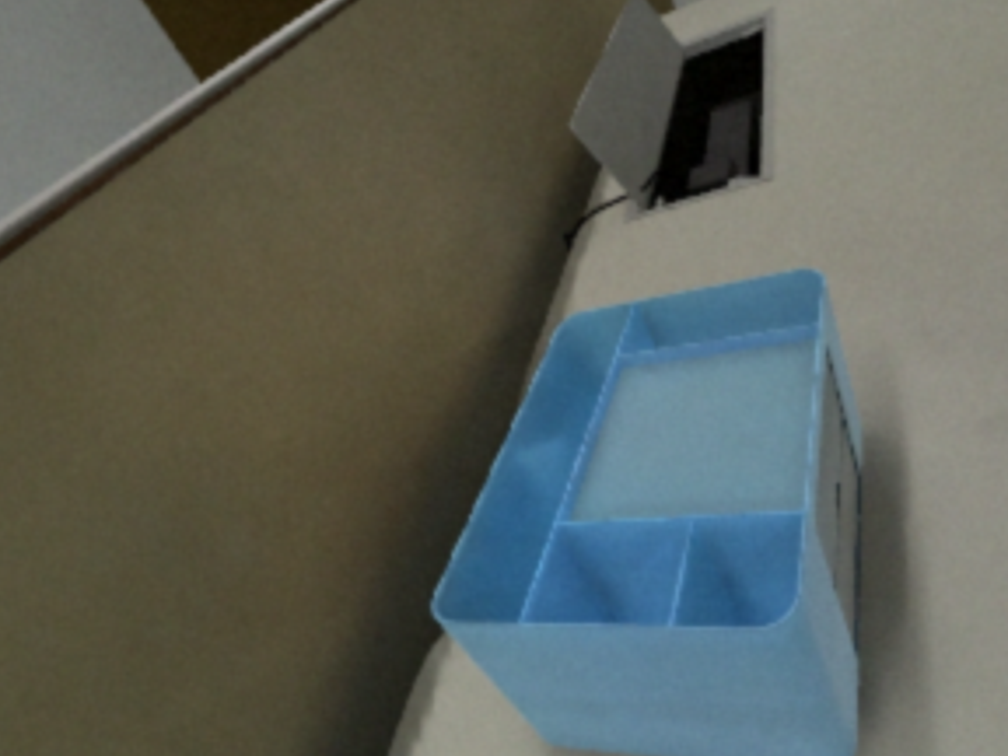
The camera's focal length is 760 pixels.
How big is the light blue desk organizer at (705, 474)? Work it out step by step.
Physical span ≈ 22.1 cm
Opposite edges: (645, 298), (645, 755)
Span in pixels = 755 - 298 = 457 px
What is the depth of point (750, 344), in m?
0.339
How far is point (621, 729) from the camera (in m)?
0.306
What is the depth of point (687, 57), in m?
1.048
